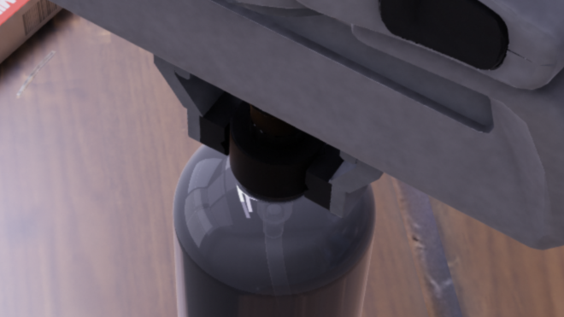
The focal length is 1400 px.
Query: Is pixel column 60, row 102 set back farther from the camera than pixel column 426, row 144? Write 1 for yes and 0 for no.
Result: 1
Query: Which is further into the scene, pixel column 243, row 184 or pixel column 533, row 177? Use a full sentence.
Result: For pixel column 243, row 184 versus pixel column 533, row 177, the deeper object is pixel column 243, row 184.
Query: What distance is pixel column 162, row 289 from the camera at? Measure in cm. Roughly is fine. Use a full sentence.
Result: Along the camera's viewing axis, pixel column 162, row 289 is 73cm out.
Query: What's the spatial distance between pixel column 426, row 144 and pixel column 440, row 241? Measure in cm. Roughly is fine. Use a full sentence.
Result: The distance separating pixel column 426, row 144 and pixel column 440, row 241 is roughly 39cm.
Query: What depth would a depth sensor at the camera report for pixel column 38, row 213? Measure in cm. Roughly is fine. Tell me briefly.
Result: From the lens, pixel column 38, row 213 is about 76cm away.
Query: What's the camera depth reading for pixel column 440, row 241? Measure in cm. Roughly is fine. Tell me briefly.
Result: The scene depth at pixel column 440, row 241 is 76cm.
